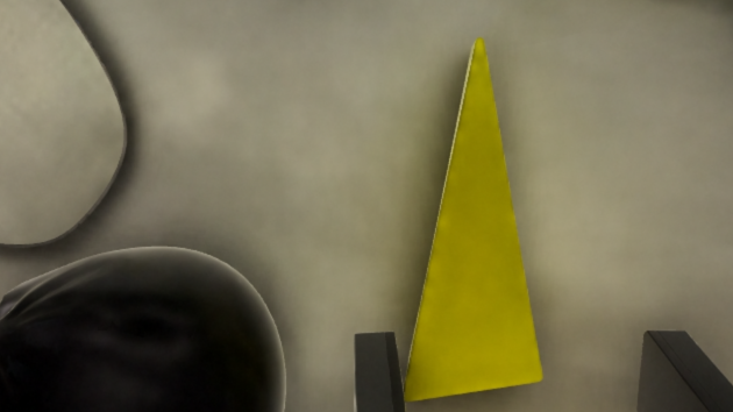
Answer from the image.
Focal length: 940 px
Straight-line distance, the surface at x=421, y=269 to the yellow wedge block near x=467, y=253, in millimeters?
32 mm
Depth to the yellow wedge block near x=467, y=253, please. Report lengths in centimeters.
16.0 cm
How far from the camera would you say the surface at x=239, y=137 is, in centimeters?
19.0 cm
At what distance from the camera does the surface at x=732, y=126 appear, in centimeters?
18.5 cm
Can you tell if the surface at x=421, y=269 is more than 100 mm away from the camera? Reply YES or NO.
YES
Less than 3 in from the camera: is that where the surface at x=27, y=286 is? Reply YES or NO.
NO
